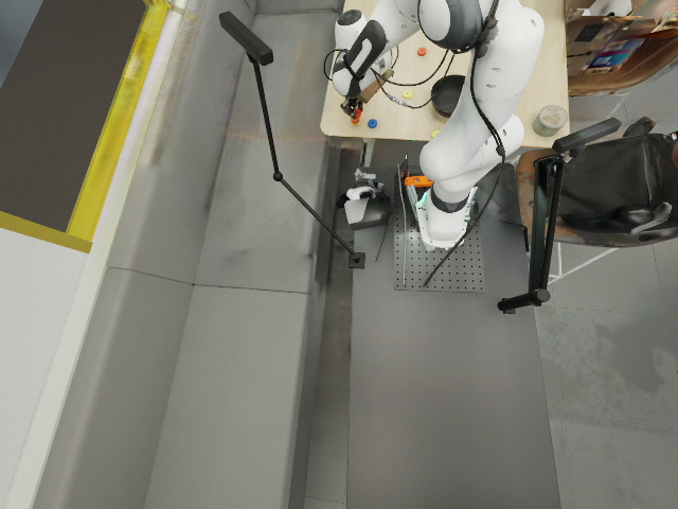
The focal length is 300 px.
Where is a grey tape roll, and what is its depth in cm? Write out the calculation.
Pixel: (552, 130)
Edges: (538, 112), (561, 129)
Size in the image = sqrt((561 - 538)^2 + (129 - 112)^2) = 29 px
True size ≈ 9.4 cm
Distance from the camera = focal length * true size / size in the image = 300 * 9.4 / 29 = 97.2 cm
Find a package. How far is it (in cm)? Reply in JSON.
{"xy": [620, 45], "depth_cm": 124.3}
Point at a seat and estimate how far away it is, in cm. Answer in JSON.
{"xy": [589, 238], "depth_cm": 118.0}
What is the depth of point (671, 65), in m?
1.23
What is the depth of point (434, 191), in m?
0.92
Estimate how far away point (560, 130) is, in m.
1.05
